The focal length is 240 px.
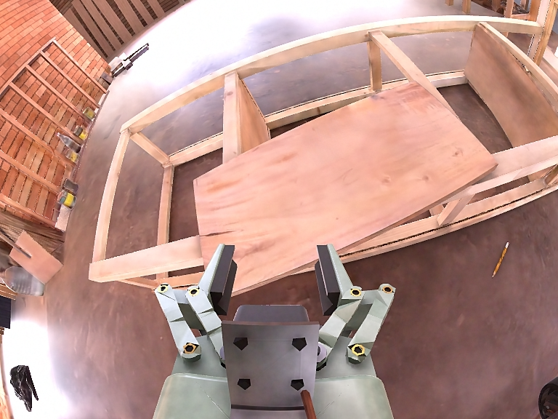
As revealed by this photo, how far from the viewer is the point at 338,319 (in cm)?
10.5

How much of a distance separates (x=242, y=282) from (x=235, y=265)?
17.5cm

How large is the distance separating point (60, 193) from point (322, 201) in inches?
73.28

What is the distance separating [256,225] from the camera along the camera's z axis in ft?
1.235

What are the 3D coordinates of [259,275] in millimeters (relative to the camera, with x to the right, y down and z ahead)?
(-29, 95, 338)

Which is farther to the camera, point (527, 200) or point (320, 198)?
point (527, 200)

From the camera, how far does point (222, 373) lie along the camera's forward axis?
0.273 feet

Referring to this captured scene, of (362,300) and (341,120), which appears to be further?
(341,120)

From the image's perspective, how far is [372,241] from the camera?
0.575 metres

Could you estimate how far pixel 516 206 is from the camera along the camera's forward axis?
0.478 m

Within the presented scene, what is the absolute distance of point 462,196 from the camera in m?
0.333

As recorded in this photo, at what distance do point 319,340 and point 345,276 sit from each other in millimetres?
53

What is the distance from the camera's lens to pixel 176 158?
3.150 ft

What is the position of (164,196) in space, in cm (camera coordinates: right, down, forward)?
(-47.1, -5.2, 91.7)

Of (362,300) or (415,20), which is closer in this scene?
(362,300)

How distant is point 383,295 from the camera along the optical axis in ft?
0.387

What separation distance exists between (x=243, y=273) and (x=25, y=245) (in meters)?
1.698

